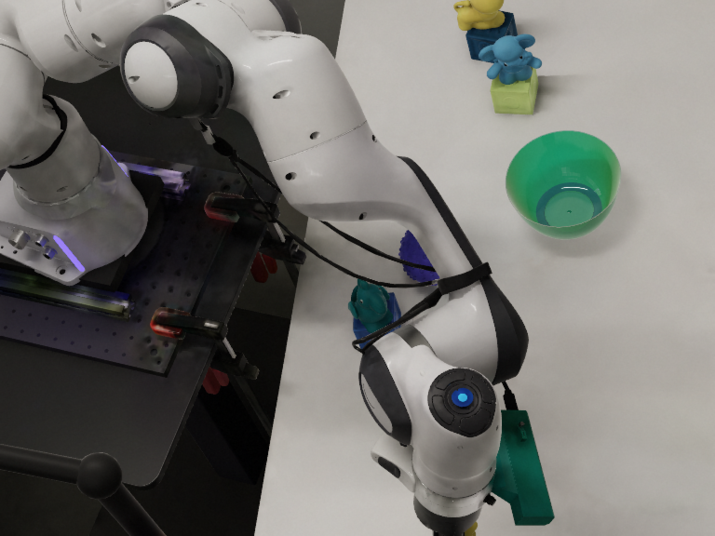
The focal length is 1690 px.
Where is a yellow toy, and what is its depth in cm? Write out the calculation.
Position in the image: (488, 16)
Opposite edges: (457, 15), (503, 13)
Span in pixels = sqrt((503 - 457)**2 + (15 - 13)**2) = 46 px
Physical span ~ 6.6 cm
Depth = focal length * physical span / span in pixels = 1690 * 6.6 / 46 = 242.5 cm
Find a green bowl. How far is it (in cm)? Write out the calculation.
Position in the image: (539, 181)
Opposite edges: (525, 222), (605, 142)
Span in pixels = sqrt((605 - 525)**2 + (222 - 142)**2) = 113 px
Physical span ~ 15.5 cm
Depth = focal length * physical span / span in pixels = 1690 * 15.5 / 113 = 231.8 cm
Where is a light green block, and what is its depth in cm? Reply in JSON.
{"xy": [521, 92], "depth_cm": 231.5}
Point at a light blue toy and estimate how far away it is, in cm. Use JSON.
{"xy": [509, 66], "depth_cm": 227.5}
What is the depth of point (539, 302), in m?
2.20
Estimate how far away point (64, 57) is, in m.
1.80
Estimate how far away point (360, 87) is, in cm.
244.5
